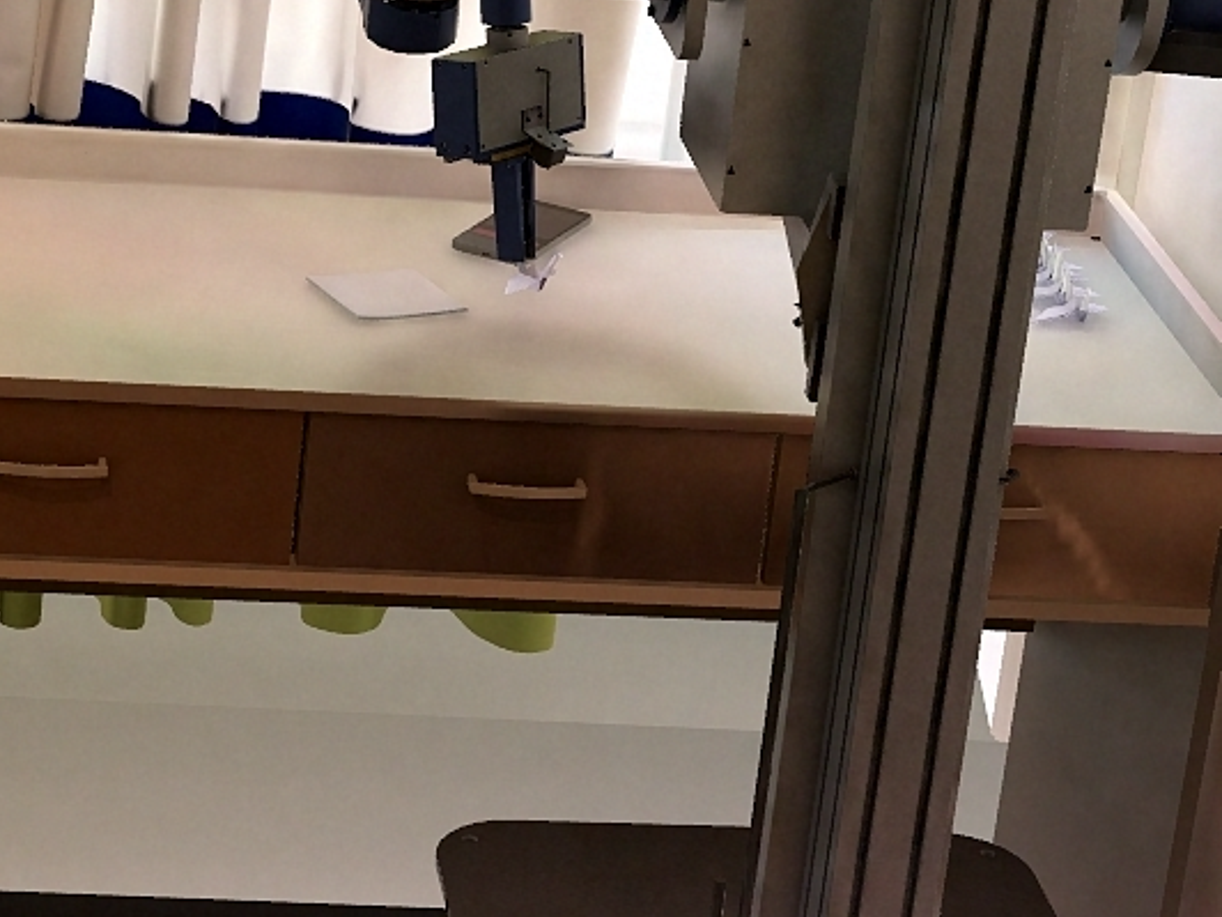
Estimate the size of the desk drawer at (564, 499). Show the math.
True size ≈ 38.6 cm
Endpoints: (300, 488), (766, 509)
Size in the image = sqrt((766 - 300)^2 + (509 - 488)^2) = 466 px
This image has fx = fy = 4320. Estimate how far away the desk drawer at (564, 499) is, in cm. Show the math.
Depth = focal length * true size / size in the image = 4320 * 38.6 / 466 = 357.8 cm
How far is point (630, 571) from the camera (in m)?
3.57
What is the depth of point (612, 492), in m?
3.54
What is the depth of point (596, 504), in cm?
354.5
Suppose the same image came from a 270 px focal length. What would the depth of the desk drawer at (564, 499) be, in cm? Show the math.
Depth = focal length * true size / size in the image = 270 * 38.6 / 466 = 22.4 cm
